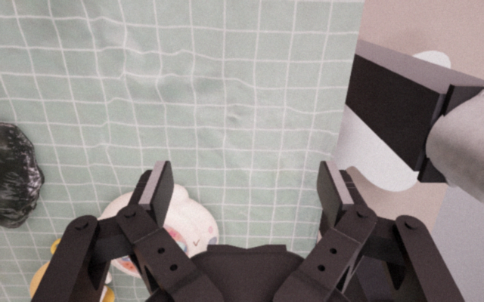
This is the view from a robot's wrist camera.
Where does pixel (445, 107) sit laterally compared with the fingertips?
Right: 312 mm.

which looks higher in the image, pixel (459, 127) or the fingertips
Pixel (459, 127).

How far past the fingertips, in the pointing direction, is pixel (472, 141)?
204 mm.

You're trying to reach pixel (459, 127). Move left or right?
Right.

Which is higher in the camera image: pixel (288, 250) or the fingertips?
The fingertips.

